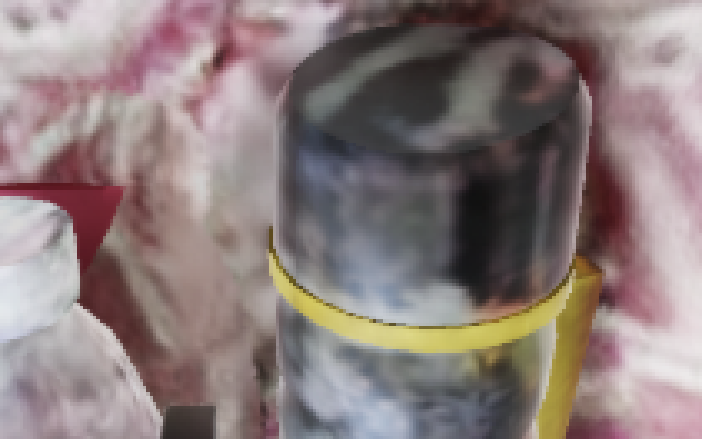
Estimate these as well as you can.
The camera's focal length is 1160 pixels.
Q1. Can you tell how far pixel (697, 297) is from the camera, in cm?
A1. about 20.9 centimeters

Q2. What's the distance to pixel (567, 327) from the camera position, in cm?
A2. about 19.9 centimeters

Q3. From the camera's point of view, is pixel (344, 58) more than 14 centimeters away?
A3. yes

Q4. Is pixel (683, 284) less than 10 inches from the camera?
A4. yes

